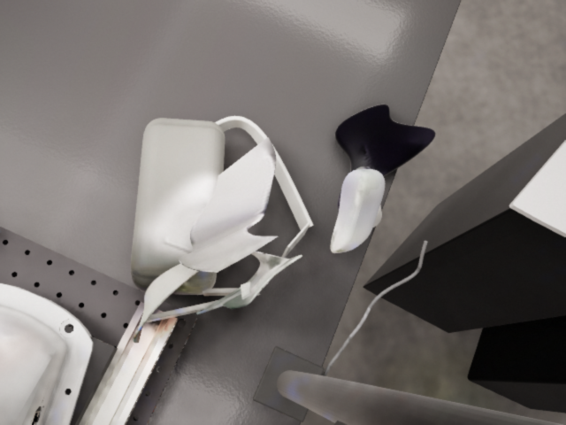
What's the distance from my viewpoint to the white handle @ x=346, y=236 (metres)? Number only. -> 0.551
What's the distance from my viewpoint to the point at x=187, y=344 (metres)? Number only. -> 0.599
What's the distance from my viewpoint to the point at x=348, y=160 (metres)? Number only. -> 0.678
What's the distance from my viewpoint to the point at x=509, y=283 (metres)? Number only. -> 0.957
What's the distance from my viewpoint to the point at x=511, y=237 (metres)? Number only. -> 0.804
What's the distance from my viewpoint to the point at x=64, y=234 (metres)? Number only. -> 0.612
